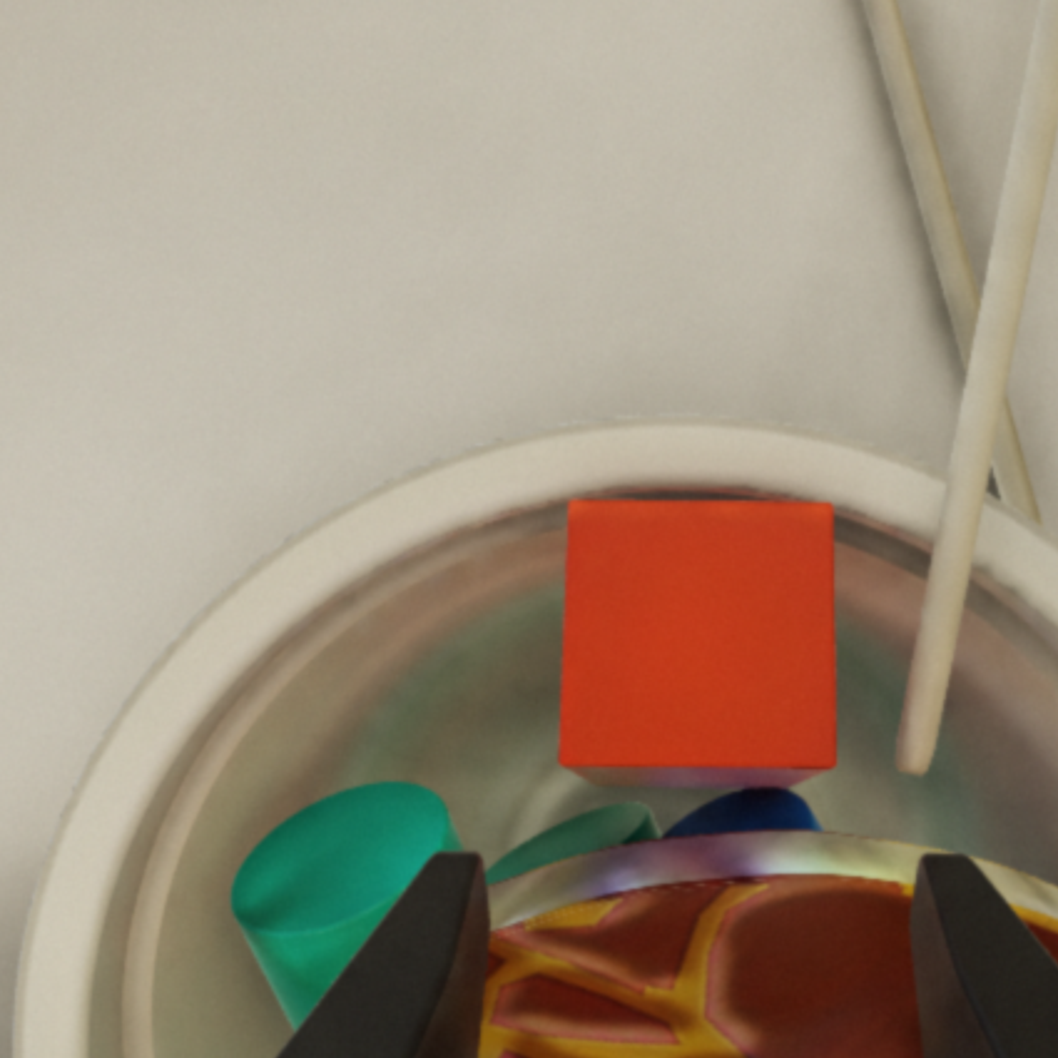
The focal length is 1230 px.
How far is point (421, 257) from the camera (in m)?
0.194
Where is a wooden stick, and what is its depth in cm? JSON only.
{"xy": [929, 155], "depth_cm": 19.3}
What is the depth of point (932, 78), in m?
0.197
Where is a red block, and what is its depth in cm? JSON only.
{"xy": [688, 586], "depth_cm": 13.2}
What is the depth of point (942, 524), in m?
0.141
